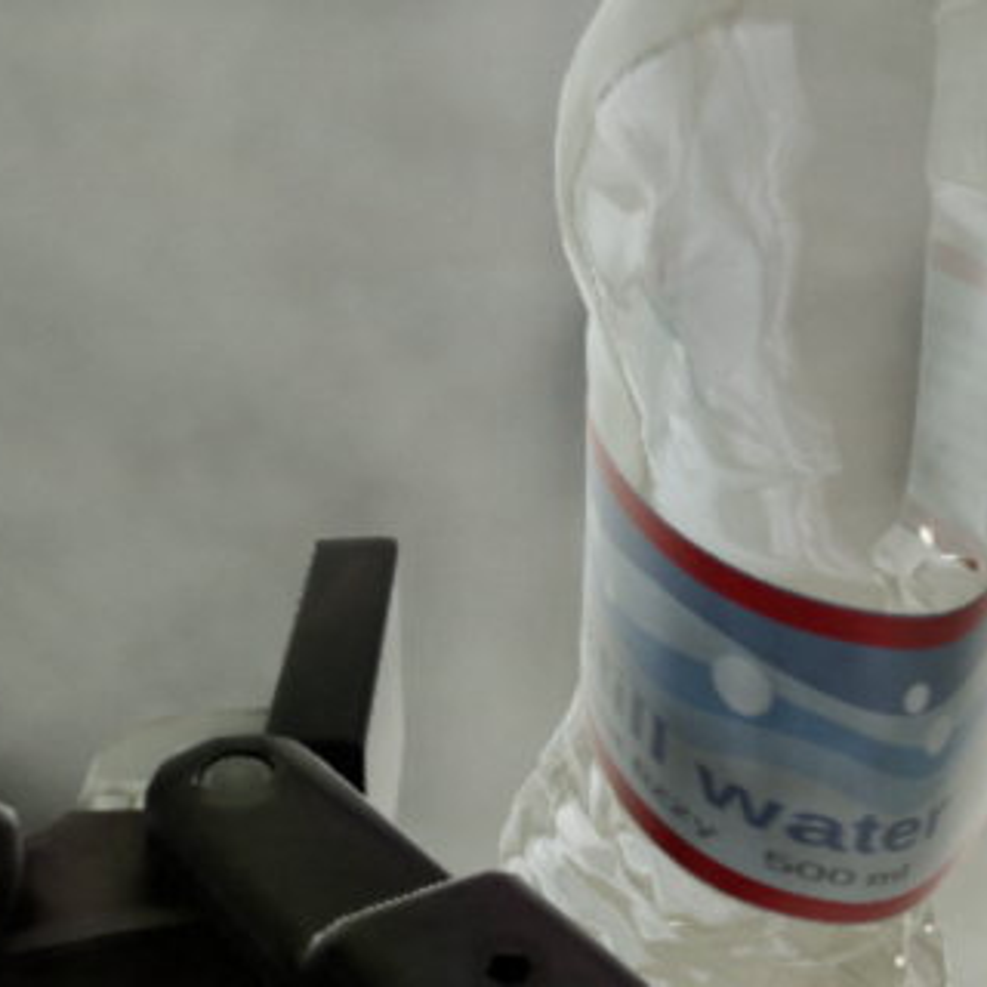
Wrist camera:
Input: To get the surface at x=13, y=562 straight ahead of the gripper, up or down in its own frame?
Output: down
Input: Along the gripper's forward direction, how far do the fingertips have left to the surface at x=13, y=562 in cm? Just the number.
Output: 3.5
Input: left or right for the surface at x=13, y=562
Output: left
